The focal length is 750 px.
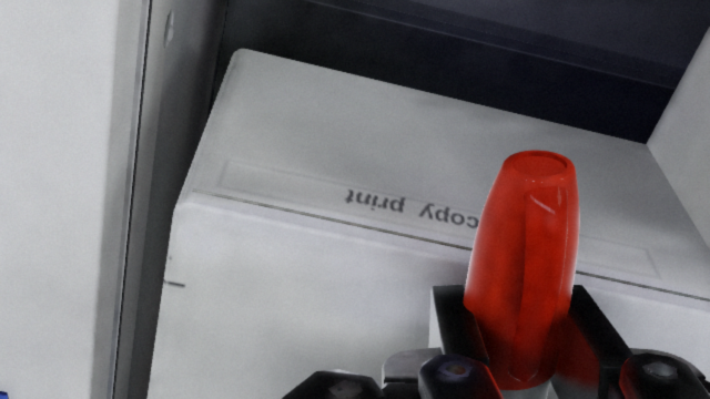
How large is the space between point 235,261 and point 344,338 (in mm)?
35

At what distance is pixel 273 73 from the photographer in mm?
226

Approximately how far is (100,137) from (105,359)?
0.091 metres

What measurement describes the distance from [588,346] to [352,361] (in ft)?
0.223

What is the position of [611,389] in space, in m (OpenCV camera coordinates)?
(0.045, 0.033, 0.131)

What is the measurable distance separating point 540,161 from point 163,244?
22.9cm

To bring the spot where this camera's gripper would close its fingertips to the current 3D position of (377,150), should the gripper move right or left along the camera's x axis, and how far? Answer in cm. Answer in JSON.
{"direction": "left", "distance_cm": 2.8}

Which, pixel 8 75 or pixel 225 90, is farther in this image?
pixel 225 90

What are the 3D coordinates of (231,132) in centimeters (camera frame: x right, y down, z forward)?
(-3.2, -1.7, 19.3)

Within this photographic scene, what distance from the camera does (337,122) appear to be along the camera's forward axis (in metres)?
0.211

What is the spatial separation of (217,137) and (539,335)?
3.67 inches

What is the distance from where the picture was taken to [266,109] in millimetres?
207

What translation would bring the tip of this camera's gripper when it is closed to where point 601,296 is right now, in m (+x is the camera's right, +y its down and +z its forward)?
(0.025, -0.006, 0.006)

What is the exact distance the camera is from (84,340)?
0.208m

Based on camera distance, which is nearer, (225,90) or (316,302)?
(316,302)

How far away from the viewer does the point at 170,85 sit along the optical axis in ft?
0.834

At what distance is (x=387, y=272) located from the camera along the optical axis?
0.570 feet

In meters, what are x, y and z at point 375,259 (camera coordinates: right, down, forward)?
(0.005, 0.014, 0.172)

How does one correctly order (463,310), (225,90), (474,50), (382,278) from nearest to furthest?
1. (463,310)
2. (382,278)
3. (225,90)
4. (474,50)

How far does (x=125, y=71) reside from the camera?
177 millimetres

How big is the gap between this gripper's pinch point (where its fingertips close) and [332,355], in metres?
0.045

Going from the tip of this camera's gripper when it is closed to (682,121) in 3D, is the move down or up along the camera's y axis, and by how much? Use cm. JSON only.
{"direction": "up", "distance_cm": 5.3}

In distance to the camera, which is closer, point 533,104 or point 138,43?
point 138,43

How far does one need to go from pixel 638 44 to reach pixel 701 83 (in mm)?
84

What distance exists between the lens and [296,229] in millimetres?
168

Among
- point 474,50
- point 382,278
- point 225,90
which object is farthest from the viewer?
point 474,50

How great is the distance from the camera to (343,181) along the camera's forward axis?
187 millimetres
